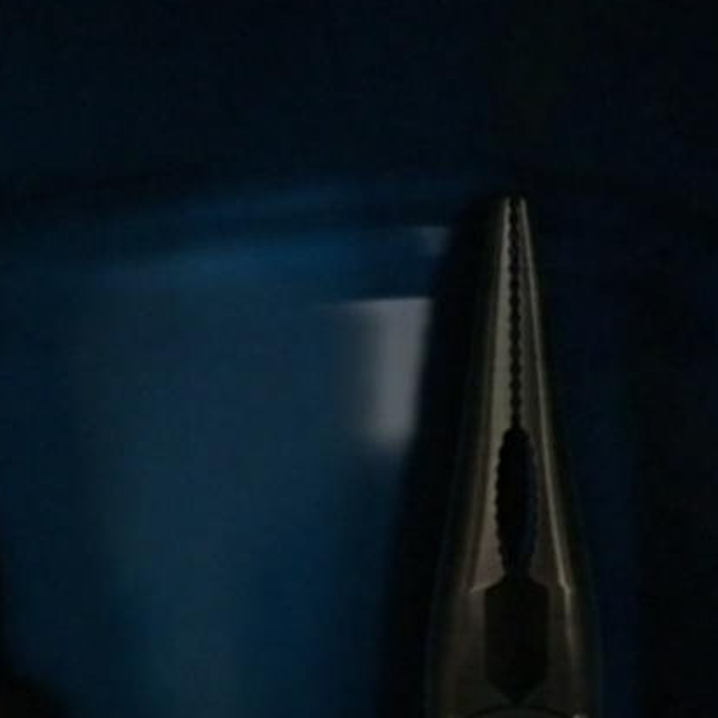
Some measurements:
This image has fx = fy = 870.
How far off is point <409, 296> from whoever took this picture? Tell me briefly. Roughly 0.083 meters.
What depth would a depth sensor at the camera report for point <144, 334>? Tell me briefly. About 0.087 meters.
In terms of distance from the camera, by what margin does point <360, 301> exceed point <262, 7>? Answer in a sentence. It's 0.037 meters deeper.
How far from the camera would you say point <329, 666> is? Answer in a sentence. It's about 0.088 meters away.
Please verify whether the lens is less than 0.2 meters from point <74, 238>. yes
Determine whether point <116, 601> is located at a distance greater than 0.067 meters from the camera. yes
